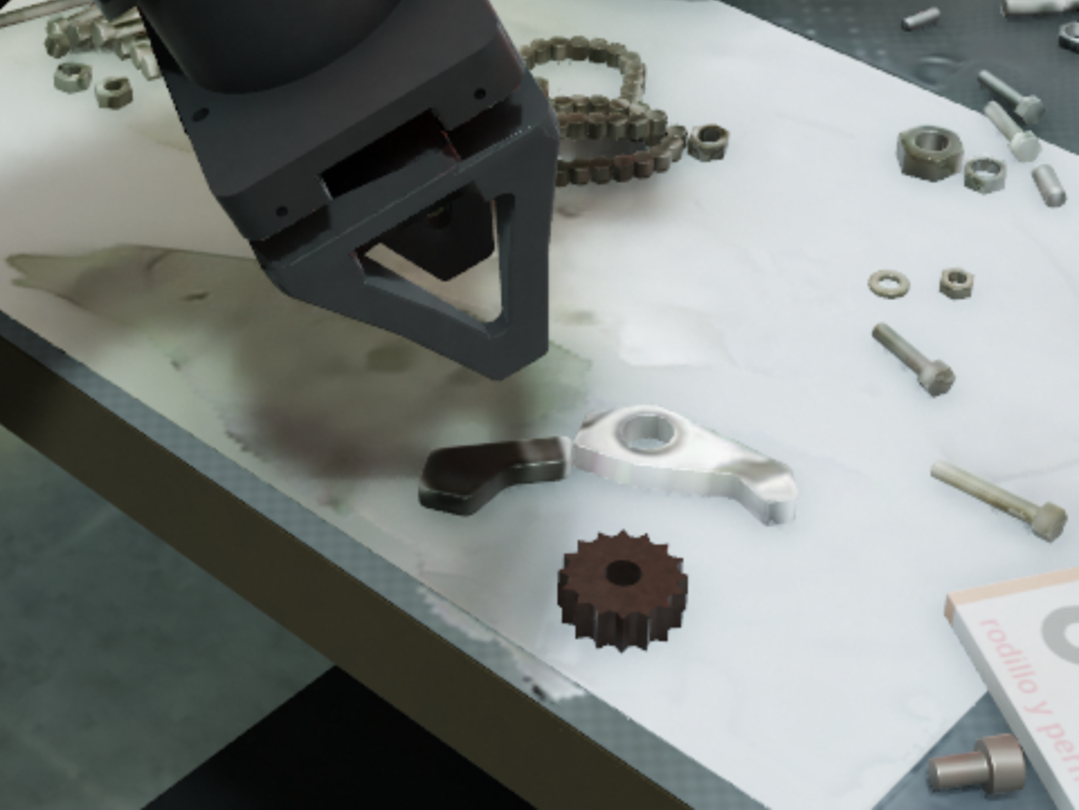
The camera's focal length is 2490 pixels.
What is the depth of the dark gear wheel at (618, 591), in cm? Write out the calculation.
Actual size ≈ 3.2 cm
Edges: (557, 591), (687, 591)
Size in pixels = 687 − 557 = 130 px
Depth = focal length × actual size / size in pixels = 2490 × 3.2 / 130 = 61.3 cm
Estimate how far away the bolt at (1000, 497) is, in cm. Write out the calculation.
Actual size ≈ 3.7 cm
Edges: (933, 464), (1062, 529)
Size in pixels = √((1062 − 933)² + (529 − 464)²) = 144 px
Depth = focal length × actual size / size in pixels = 2490 × 3.7 / 144 = 64.0 cm
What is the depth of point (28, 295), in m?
0.730
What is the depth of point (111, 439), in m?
0.698
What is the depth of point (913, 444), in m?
0.666
